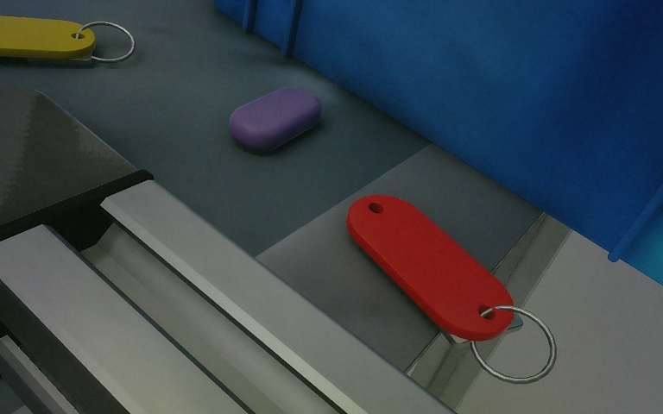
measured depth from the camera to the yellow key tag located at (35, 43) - 16.8 centimetres
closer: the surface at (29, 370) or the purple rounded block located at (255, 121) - The surface at (29, 370)
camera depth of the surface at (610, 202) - 15.5 centimetres
